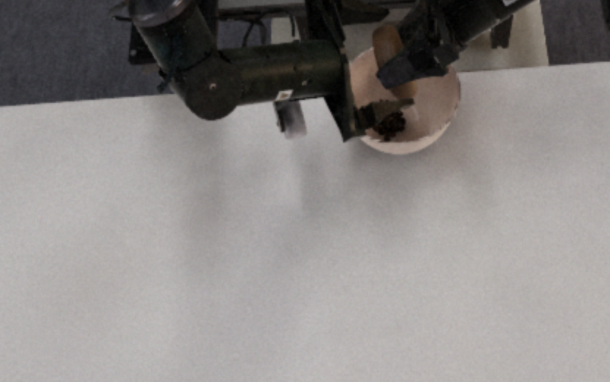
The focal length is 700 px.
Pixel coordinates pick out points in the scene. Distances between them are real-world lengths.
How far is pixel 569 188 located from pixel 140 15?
20.72 inches

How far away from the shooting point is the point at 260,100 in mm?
717

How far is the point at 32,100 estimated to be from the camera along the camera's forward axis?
6.591ft

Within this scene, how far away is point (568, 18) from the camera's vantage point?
1862 millimetres

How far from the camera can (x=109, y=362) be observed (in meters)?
0.820

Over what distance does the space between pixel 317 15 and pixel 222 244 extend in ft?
0.973

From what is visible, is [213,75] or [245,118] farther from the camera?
[245,118]

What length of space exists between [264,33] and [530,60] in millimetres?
635

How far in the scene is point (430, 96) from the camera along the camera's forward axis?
902 millimetres

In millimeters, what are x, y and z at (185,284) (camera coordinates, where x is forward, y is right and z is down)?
(851, -144, 114)

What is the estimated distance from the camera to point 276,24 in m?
1.374

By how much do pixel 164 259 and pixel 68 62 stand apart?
1.356 m

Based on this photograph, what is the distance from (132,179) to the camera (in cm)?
93.3

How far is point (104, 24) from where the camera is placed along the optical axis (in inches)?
82.67

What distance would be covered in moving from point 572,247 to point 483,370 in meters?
0.183

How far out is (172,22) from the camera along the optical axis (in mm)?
623

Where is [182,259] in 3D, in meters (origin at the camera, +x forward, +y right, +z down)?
(0.868, -0.150, 0.085)

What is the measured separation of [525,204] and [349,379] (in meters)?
0.298

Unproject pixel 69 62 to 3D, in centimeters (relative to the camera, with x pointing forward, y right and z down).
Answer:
(205.3, -66.1, -35.8)
